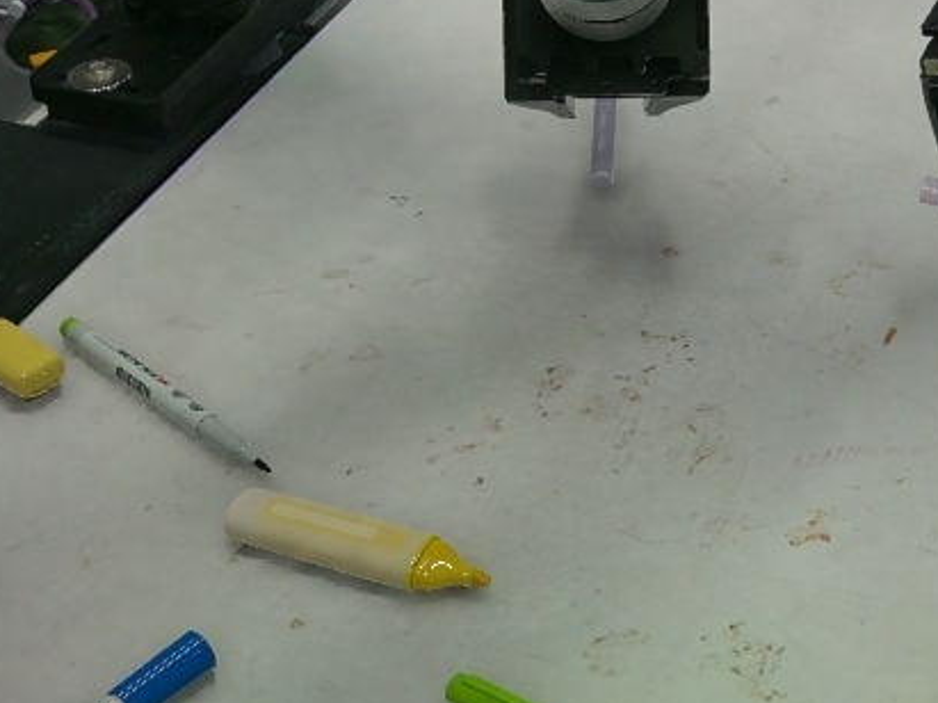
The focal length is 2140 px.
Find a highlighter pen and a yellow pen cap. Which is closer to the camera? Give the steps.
Highlighter pen: at (439, 567), depth ≈ 76.1 cm
Yellow pen cap: at (5, 366), depth ≈ 85.0 cm
Compare the depths: 76.1 < 85.0
Closer to the camera: highlighter pen
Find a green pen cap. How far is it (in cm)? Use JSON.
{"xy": [494, 701], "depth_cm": 70.8}
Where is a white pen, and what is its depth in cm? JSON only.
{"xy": [115, 354], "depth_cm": 86.6}
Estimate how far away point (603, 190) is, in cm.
98.2
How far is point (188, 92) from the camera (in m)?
1.032
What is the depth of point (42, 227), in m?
0.960
